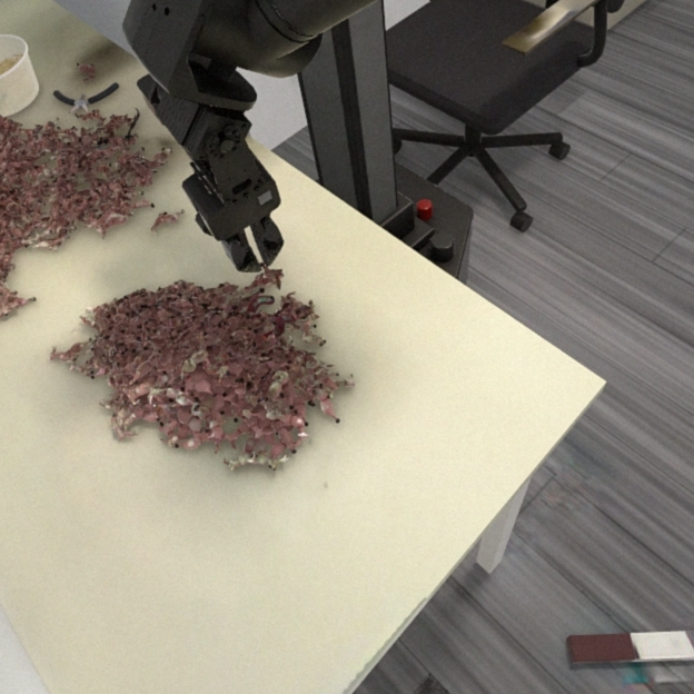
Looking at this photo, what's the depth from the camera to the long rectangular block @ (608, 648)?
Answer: By my estimate, the long rectangular block @ (608, 648) is 114.1 cm from the camera.
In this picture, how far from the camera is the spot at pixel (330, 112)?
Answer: The spot at pixel (330, 112) sits 109.9 cm from the camera.
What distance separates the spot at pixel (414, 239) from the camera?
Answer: The spot at pixel (414, 239) sits 137.3 cm from the camera.
